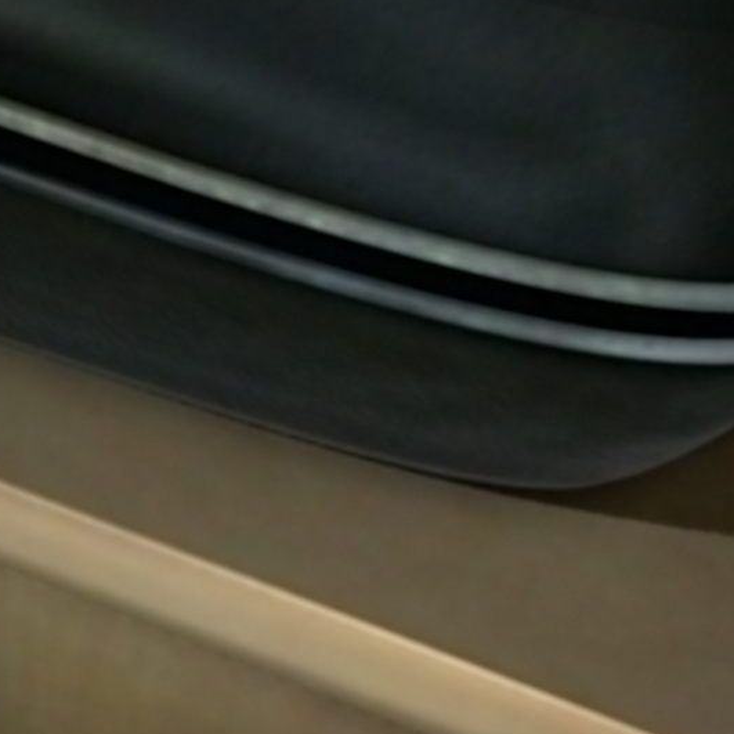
Query: Pixel [46, 314] — depth in inches? Digits only.
Result: 15.0
Query: Straight-line distance, pixel [246, 675] to pixel [503, 683] in inches? Digits only.
Result: 17.7
Query: Report the depth value at pixel [503, 683]. Use inches. Digits only.
Result: 14.9
Query: What's the distance to pixel [246, 675] from the camera position in inches? Digits only.
Result: 32.3
Query: What's the camera depth reading for pixel [120, 532] in inches? Digits only.
Result: 15.2
Query: Say the depth of pixel [132, 566]. Use inches. Digits only.
Result: 15.4
